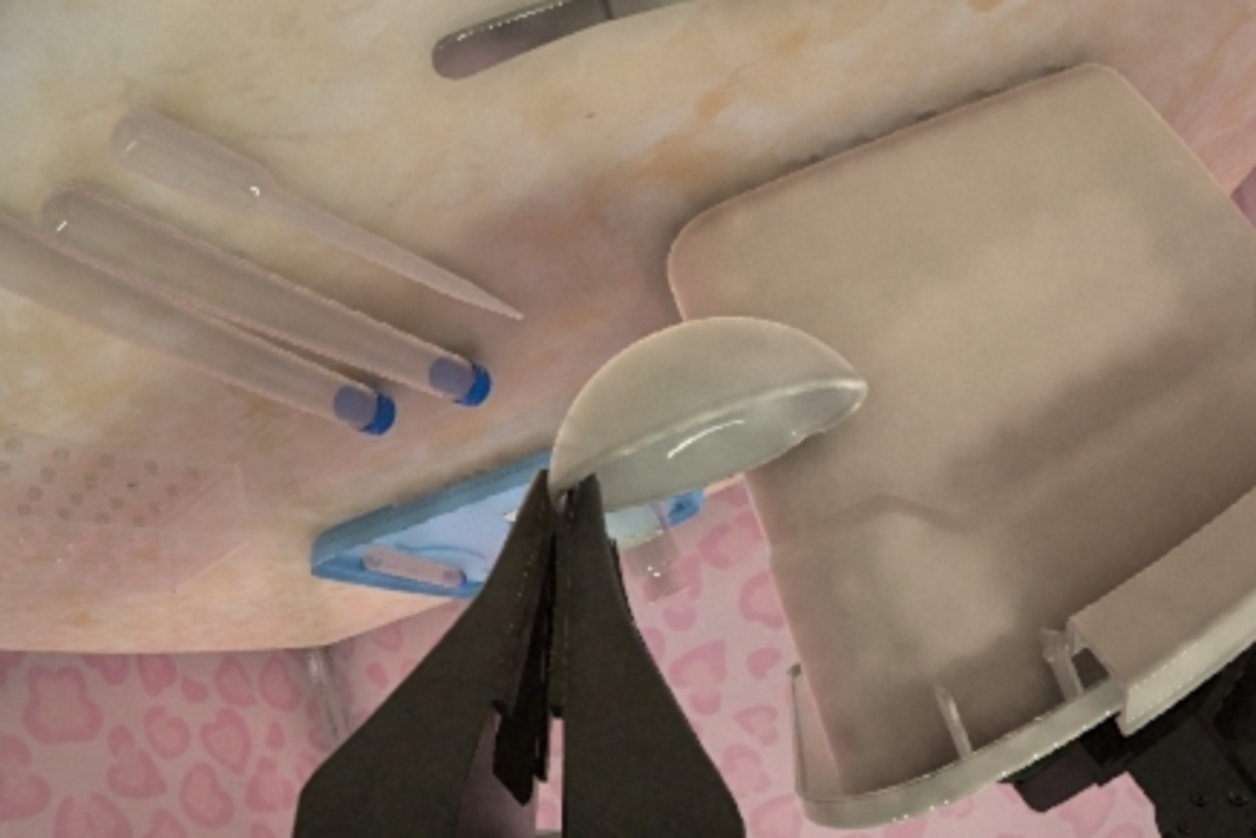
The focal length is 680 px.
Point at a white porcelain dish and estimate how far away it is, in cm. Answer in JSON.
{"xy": [787, 387], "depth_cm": 10.1}
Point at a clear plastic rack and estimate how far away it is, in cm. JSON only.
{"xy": [4, 496], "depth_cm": 17.2}
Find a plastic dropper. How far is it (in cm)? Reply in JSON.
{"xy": [191, 162], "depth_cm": 10.2}
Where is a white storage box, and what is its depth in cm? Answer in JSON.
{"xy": [1041, 528], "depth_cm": 14.0}
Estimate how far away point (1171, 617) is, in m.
0.103
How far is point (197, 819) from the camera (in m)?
0.484
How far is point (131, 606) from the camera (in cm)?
35.0
